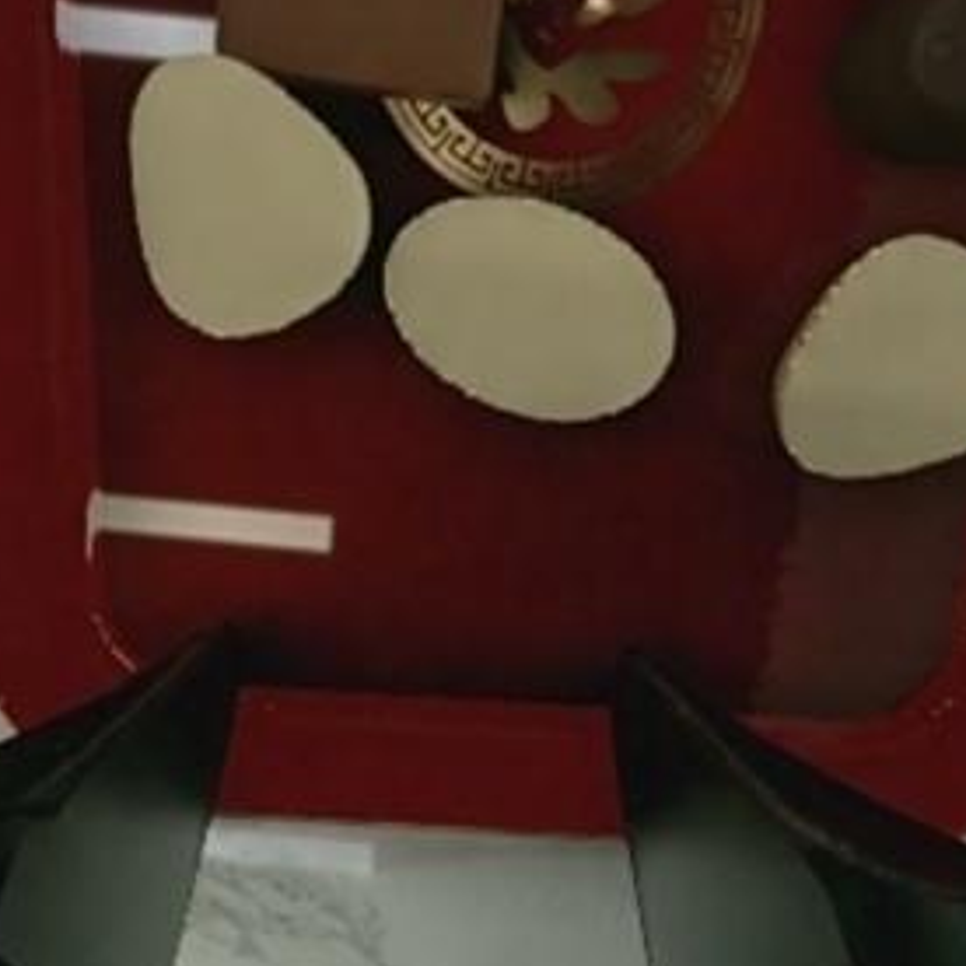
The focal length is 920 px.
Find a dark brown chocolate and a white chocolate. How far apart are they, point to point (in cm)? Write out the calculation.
Dark brown chocolate: pixel (911, 78), depth ~ 11.7 cm
White chocolate: pixel (512, 292), depth ~ 12.6 cm
Difference in the image plane ~ 5.5 cm
Depth difference = 12.6 - 11.7 = 0.9 cm
Total distance = sqrt(difference in the image plane**2 + depth difference**2) = sqrt(5.5**2 + 0.9**2) = 5.6 cm
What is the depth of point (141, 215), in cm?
12.3
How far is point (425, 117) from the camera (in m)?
0.133
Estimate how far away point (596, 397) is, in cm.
12.9
